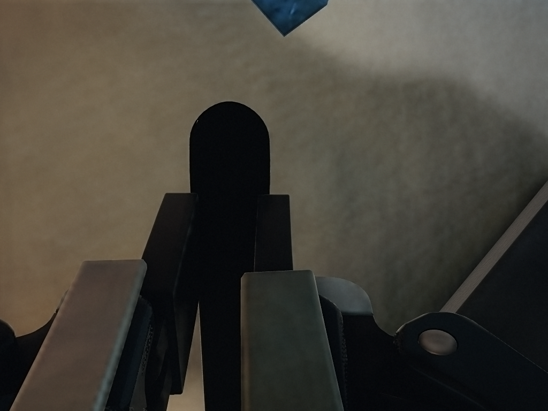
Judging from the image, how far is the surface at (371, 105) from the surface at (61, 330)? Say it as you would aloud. sixteen centimetres
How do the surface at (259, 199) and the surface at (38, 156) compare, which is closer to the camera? the surface at (259, 199)
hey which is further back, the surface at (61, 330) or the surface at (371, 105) the surface at (371, 105)
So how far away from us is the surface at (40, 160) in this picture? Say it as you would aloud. twenty-one centimetres
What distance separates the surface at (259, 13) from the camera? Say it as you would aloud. twenty-three centimetres
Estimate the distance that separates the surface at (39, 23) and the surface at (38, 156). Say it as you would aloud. five centimetres
